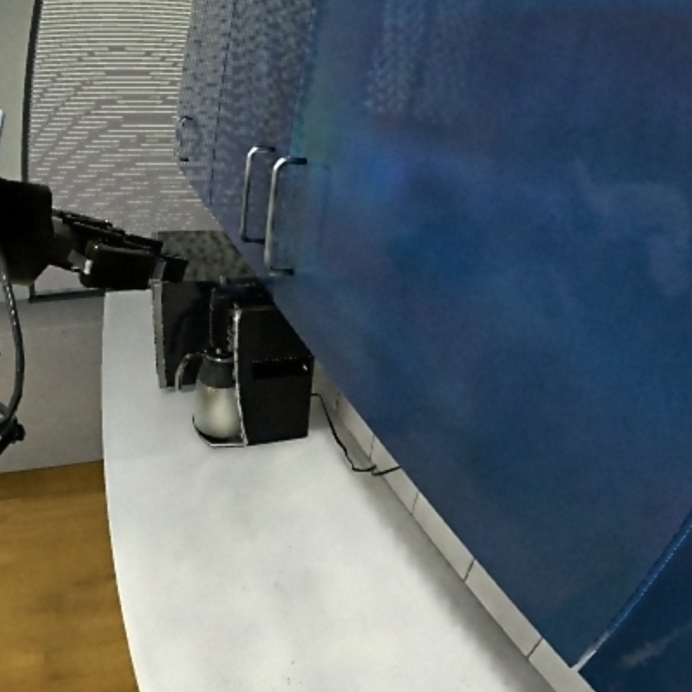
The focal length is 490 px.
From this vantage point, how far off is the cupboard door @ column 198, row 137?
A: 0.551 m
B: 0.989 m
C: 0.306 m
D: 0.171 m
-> B
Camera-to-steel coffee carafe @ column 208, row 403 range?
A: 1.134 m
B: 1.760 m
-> A
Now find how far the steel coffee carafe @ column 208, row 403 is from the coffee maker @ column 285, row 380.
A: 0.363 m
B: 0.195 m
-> B
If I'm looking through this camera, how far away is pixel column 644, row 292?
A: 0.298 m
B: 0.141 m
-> B
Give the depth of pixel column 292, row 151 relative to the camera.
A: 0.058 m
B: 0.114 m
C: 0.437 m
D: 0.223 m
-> C
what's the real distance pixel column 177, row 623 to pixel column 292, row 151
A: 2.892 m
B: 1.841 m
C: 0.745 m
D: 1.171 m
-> C
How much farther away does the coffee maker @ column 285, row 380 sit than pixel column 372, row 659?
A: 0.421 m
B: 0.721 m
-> A
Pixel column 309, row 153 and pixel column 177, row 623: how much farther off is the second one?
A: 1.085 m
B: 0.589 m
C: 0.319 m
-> C
